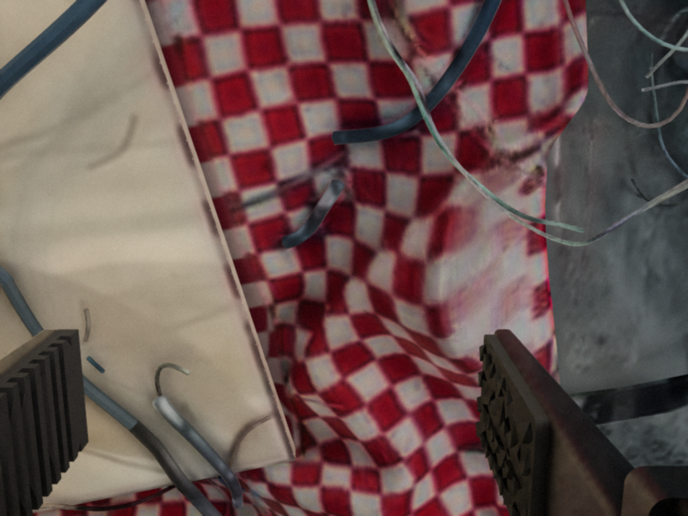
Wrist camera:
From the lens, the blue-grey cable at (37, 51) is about 7 in away.
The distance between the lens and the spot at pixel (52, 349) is 5 in.
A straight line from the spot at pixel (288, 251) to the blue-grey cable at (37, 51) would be 5 in long.
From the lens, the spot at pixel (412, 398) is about 11 in away.
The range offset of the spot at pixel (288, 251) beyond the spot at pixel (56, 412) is 6 in.
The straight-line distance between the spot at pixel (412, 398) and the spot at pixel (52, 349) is 7 in.
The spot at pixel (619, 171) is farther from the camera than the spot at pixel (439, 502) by 4 in.
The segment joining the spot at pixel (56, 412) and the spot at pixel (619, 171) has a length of 14 in.
